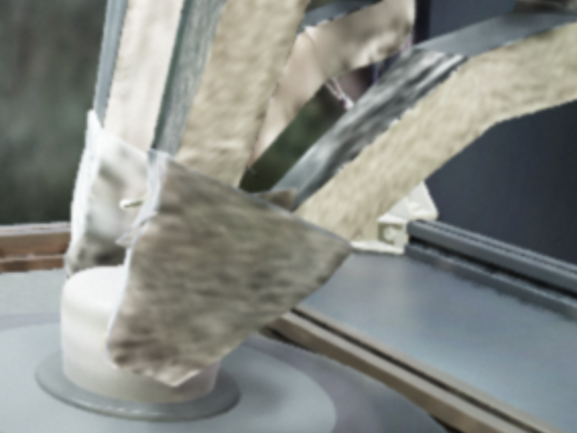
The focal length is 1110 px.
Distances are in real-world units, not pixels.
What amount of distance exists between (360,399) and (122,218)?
0.049 m

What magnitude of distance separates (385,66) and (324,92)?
3.8cm

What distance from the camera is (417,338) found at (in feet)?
1.639

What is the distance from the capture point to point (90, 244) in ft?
0.592

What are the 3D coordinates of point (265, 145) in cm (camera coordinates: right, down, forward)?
(-0.4, -1.2, 19.1)

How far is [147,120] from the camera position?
7.21 inches

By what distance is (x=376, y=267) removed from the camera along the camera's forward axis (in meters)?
0.622

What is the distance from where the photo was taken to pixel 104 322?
0.159 meters

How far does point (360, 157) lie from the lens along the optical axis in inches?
5.63

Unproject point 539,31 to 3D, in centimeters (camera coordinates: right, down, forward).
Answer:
(3.0, -2.3, 14.1)

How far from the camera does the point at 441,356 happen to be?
0.477m

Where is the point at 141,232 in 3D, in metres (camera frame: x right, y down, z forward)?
(-0.019, 0.002, 0.143)

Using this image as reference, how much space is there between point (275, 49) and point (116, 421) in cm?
5.9

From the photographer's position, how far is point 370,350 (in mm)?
419

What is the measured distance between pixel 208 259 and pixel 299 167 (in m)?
0.019

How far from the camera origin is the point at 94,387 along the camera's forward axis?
0.533 feet
